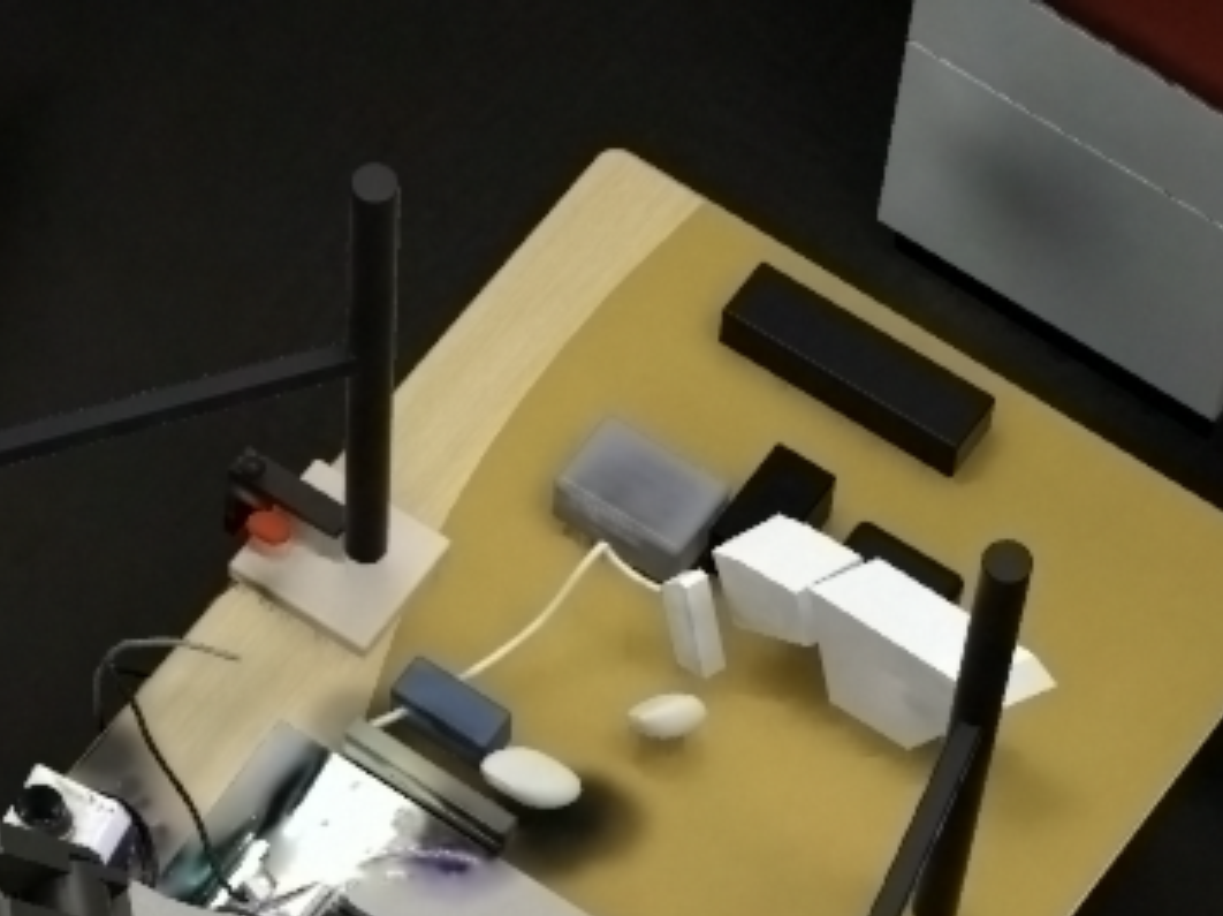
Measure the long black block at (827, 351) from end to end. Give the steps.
True size ≈ 22.5 cm
Endpoints: (732, 295), (979, 442)
Apparent size = sqrt((979 - 732)^2 + (442 - 295)^2) = 287 px
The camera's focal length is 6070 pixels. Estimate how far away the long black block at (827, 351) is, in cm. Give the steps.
Distance from the camera = focal length * true size / apparent size = 6070 * 22.5 / 287 = 475.9 cm
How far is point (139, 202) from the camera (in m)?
5.848
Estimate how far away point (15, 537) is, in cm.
566.9
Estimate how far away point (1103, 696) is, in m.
4.631
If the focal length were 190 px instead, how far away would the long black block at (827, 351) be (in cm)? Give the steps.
Distance from the camera = focal length * true size / apparent size = 190 * 22.5 / 287 = 14.9 cm
